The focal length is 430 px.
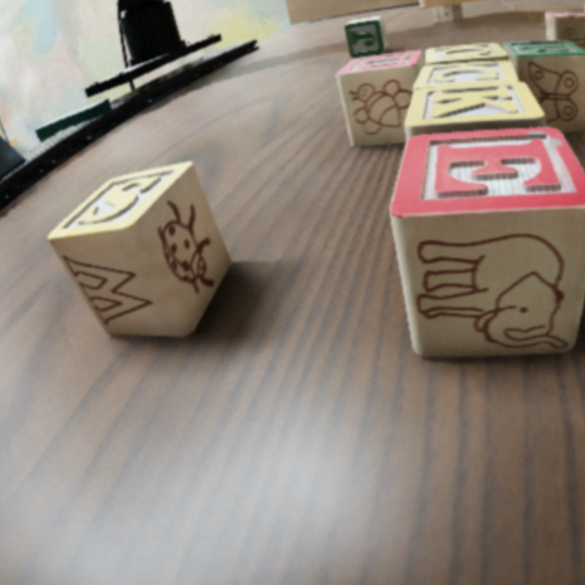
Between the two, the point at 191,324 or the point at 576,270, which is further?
the point at 191,324

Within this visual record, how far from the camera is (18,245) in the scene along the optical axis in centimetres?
18.8

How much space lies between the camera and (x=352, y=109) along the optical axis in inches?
5.76

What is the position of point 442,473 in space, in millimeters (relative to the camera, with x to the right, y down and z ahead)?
(21, 27, 57)

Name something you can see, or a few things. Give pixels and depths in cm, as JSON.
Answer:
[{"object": "block", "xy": [138, 282], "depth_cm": 8.9}]

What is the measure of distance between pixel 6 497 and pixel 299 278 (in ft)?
0.287

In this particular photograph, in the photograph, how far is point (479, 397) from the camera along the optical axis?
0.210 ft

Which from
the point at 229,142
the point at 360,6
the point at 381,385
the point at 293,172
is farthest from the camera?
the point at 360,6

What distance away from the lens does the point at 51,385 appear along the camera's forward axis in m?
0.098

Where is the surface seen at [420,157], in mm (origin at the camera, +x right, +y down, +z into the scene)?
(21, -23, 68)

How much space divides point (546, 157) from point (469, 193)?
1.7cm

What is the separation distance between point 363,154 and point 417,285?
0.102 metres

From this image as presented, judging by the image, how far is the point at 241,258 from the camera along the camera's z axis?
0.386ft

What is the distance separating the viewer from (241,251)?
121 millimetres

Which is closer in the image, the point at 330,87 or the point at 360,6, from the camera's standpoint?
the point at 330,87

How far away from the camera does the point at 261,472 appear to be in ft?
0.218

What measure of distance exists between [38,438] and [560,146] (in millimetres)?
123

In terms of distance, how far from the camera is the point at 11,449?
3.31 inches
